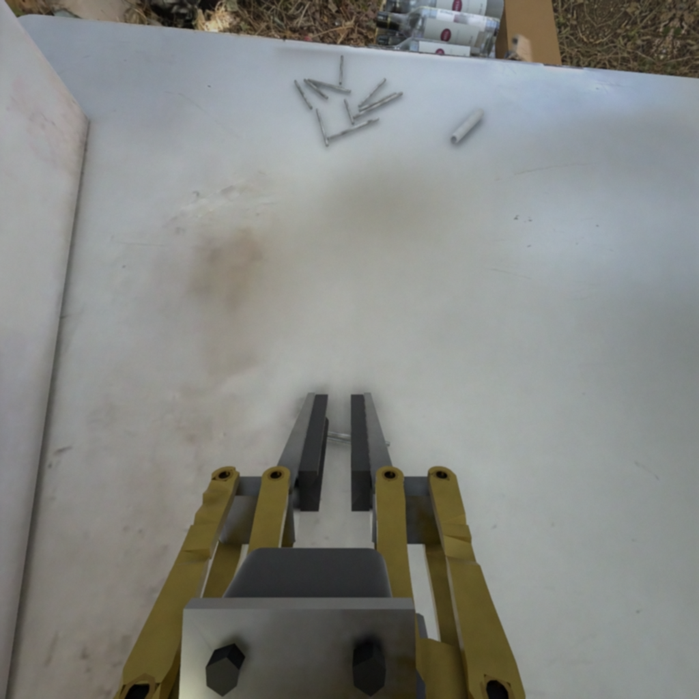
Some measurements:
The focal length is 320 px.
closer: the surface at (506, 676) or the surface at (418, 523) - the surface at (506, 676)
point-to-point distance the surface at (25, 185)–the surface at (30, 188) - 0.3 cm
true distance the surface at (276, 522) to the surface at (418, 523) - 5.1 cm
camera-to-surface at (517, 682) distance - 6.1 cm
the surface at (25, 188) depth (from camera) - 21.3 cm
